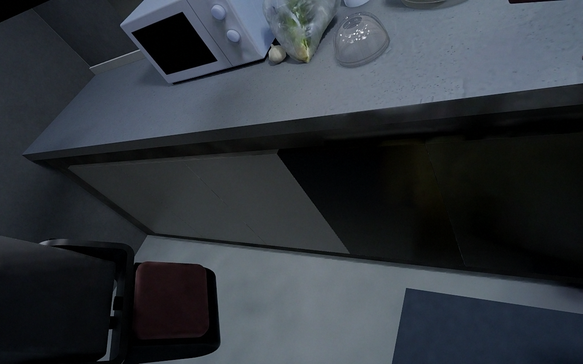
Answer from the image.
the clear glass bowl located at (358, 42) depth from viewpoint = 82.7 cm.
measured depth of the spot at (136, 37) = 120.8 cm.
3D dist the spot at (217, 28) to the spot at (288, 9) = 23.4 cm.
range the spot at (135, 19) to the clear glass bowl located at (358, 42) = 73.6 cm.
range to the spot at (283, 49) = 105.4 cm.
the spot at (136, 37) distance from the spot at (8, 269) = 130.0 cm.
